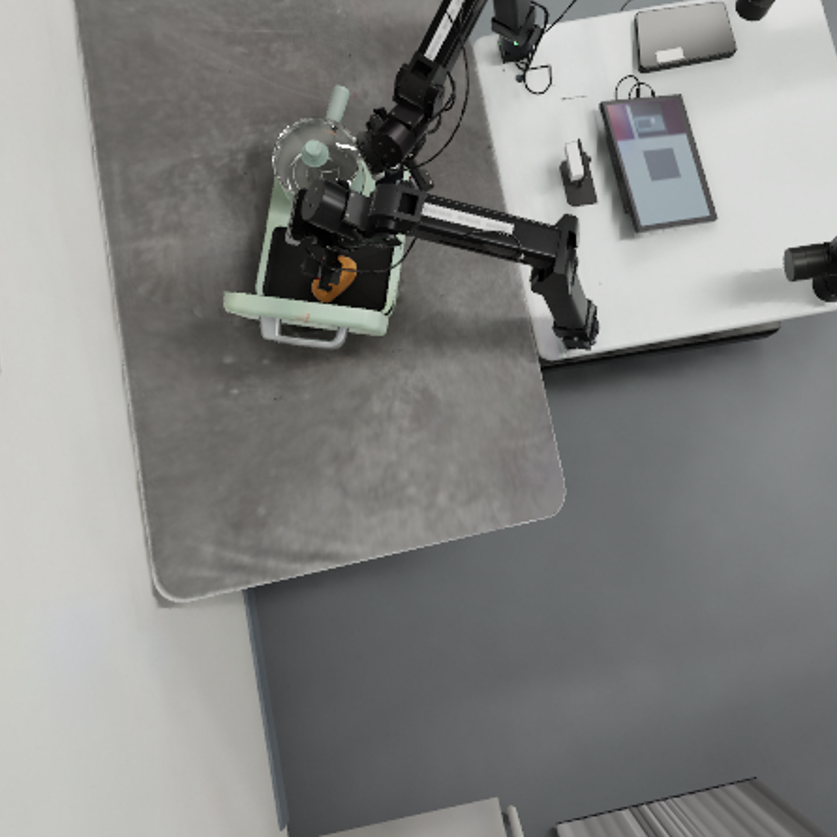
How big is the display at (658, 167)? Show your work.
True size ~ 27.2 cm
Edge pixels: (640, 97), (674, 226)
Size in pixels = sqrt((674 - 640)**2 + (226 - 97)**2) = 133 px
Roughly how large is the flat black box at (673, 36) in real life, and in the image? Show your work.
True size ~ 19.4 cm
Edge pixels: (636, 43), (731, 27)
Size in pixels = sqrt((731 - 636)**2 + (43 - 27)**2) = 96 px
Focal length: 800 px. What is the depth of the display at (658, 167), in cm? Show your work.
Depth = focal length * true size / size in pixels = 800 * 27.2 / 133 = 163.6 cm
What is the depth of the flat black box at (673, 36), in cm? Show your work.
Depth = focal length * true size / size in pixels = 800 * 19.4 / 96 = 161.7 cm
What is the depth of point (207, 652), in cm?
170.6
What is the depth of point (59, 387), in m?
1.238
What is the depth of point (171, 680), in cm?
146.8
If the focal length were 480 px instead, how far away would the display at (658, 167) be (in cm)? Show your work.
Depth = focal length * true size / size in pixels = 480 * 27.2 / 133 = 98.2 cm
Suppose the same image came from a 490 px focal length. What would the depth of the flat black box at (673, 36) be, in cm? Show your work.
Depth = focal length * true size / size in pixels = 490 * 19.4 / 96 = 99.0 cm
